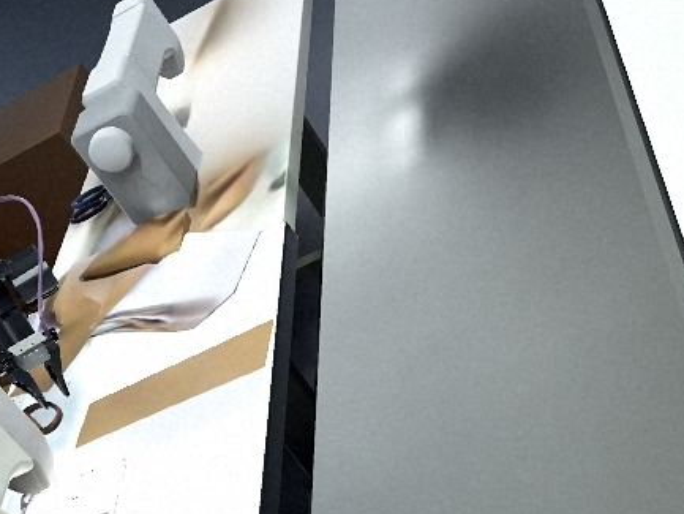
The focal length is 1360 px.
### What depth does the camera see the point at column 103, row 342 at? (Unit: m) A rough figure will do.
2.3m

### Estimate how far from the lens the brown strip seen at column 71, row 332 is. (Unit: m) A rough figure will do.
2.3m

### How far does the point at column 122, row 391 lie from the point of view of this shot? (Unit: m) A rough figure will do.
2.1m

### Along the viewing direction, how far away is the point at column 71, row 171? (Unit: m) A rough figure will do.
3.8m

